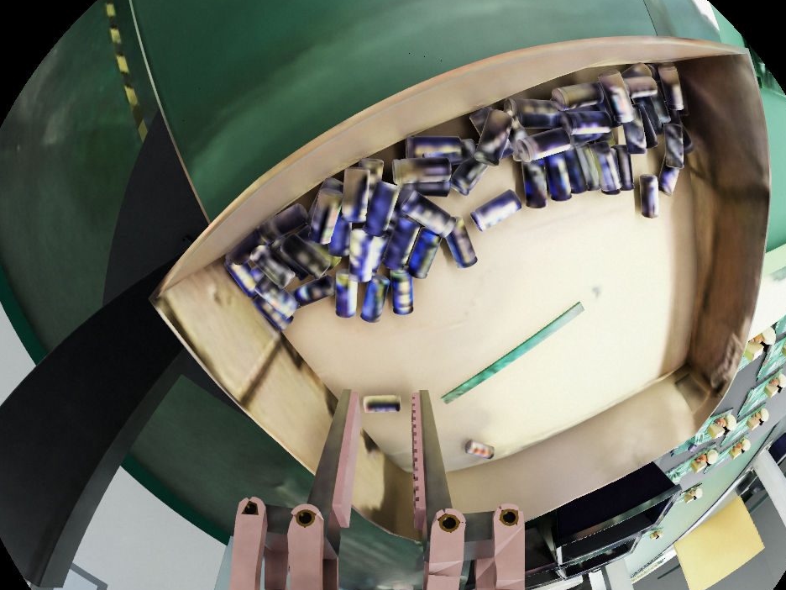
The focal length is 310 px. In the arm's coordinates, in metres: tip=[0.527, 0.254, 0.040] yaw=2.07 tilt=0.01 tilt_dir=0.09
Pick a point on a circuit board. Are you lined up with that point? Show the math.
Circuit board: at (746, 403)
Where the gripper would land: (386, 387)
Offset right in the image ≈ 0.373 m
Offset up in the image ≈ -0.055 m
Image right, in the arm's axes = (cos(yaw), sin(yaw)) = (cos(2.07), sin(2.07)) = (-0.479, 0.878)
Image up, in the arm's axes = (-sin(yaw), cos(yaw)) = (-0.878, -0.479)
Move = offset right · image right + offset up · image up = 0.373 · (-0.479, 0.878) + (-0.055) · (-0.878, -0.479) = (-0.130, 0.354) m
Goal = tip + move = (0.527, 0.254) + (-0.130, 0.354) = (0.397, 0.608) m
Distance to move = √((-0.130)² + 0.354²) = 0.377 m
Lined up (within 0.02 m)? 0.377 ≥ 0.02, so no
